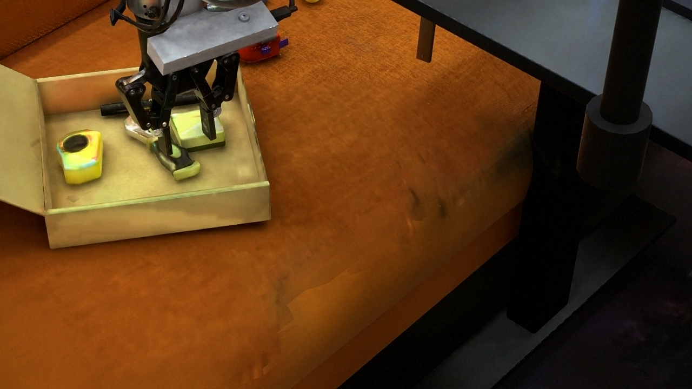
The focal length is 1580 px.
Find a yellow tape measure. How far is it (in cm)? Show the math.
Position in the image: (73, 145)
Endpoints: (58, 160), (102, 153)
Apparent size = sqrt((102 - 58)**2 + (160 - 153)**2) = 45 px
True size ~ 5.0 cm
Depth = focal length * true size / apparent size = 1580 * 5.0 / 45 = 175.6 cm
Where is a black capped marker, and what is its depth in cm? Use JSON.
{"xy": [113, 109], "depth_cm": 185.7}
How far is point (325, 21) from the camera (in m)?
2.02
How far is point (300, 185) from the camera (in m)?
1.79
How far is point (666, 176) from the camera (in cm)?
248.3
